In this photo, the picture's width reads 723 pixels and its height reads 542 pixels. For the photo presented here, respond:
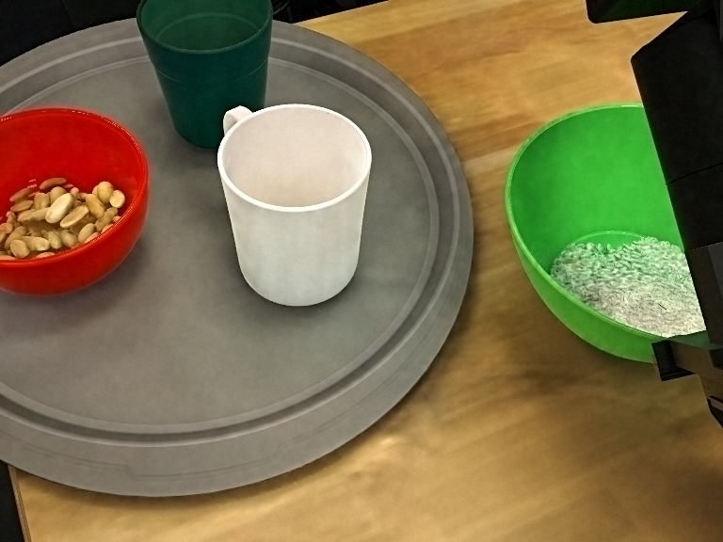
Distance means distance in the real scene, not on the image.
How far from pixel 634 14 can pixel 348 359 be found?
0.211m

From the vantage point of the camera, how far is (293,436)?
1.259 feet

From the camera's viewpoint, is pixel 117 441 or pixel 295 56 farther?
pixel 295 56

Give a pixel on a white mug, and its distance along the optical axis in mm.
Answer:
(281, 158), 437 mm

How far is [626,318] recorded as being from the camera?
1.410ft

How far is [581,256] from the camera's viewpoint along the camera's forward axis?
1.523 ft

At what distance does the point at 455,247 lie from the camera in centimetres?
45.7

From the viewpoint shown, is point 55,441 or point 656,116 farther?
point 55,441

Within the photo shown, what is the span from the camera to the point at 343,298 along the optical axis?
1.458ft

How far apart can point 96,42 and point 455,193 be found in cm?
26.8

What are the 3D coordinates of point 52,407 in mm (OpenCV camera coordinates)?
(-148, 66, 398)

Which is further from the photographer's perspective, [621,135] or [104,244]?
[621,135]

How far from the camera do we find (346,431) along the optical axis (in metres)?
0.385

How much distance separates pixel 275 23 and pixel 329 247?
0.797 ft

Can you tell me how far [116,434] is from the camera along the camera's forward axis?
388mm

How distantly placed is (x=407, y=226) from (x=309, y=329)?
0.091 m

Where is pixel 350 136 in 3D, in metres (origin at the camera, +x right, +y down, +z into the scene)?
(-0.005, -0.067, 0.412)

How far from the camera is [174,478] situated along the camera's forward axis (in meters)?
0.368

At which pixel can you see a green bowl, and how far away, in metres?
(618,164), 0.465 metres
